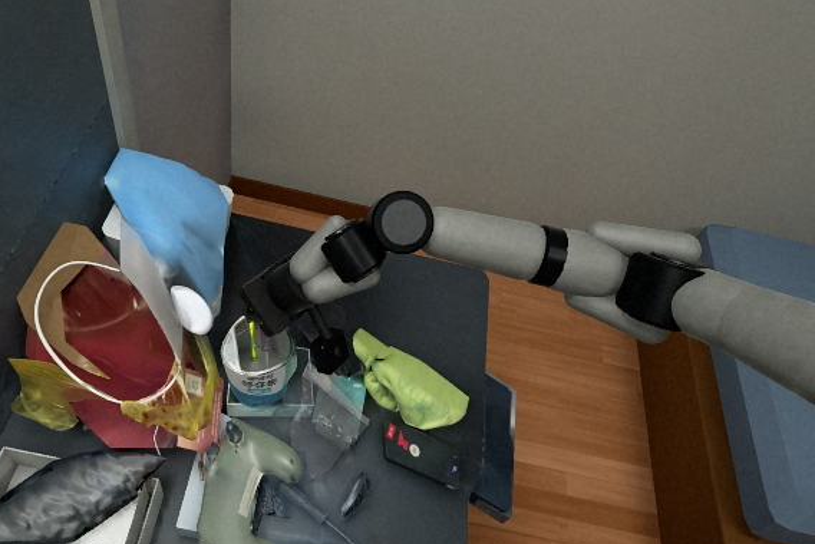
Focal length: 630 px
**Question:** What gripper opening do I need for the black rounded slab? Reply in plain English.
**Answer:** The black rounded slab is approximately 6.0 centimetres in width.

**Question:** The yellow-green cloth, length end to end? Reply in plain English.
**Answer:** Based on the photo, the length of the yellow-green cloth is estimated at 18.5 centimetres.

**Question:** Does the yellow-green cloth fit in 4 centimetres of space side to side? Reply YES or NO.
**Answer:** NO.

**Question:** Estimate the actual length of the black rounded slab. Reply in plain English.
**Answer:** At its longest, the black rounded slab measures roughly 11.9 centimetres.

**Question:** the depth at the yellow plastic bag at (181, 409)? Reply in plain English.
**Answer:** The range from the camera to the yellow plastic bag at (181, 409) is 75.8 centimetres.

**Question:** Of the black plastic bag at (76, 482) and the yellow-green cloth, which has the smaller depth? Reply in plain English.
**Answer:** From the camera's viewpoint, the closer of the black plastic bag at (76, 482) and the yellow-green cloth is the black plastic bag.

